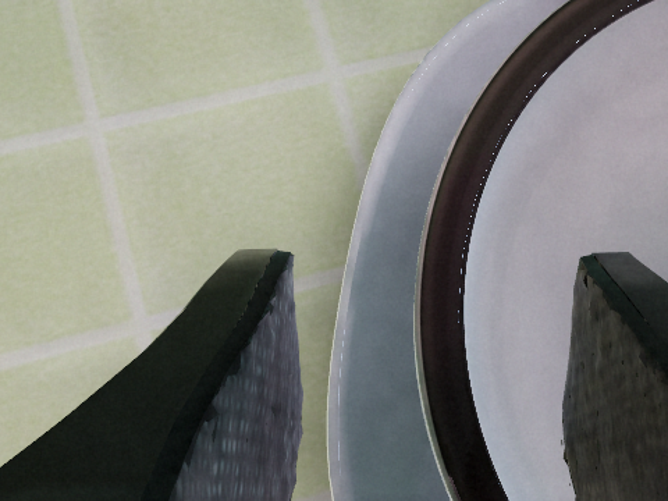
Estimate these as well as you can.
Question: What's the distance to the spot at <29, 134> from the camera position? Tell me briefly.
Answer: Estimated at 18.0 cm.

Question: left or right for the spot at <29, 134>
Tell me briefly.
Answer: Easy: left.

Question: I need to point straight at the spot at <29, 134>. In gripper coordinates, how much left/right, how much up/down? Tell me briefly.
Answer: You'd move 7.4 cm to the left and 1.5 cm down.

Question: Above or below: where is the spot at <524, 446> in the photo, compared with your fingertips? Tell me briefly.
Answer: The spot at <524, 446> appears below the fingertips in the photo.

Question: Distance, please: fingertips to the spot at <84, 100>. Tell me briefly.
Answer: 10.9 cm.

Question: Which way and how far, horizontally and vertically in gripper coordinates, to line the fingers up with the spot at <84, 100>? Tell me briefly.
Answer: Move 6.5 cm to the left and 1.1 cm down.

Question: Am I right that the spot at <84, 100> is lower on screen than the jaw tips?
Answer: No.

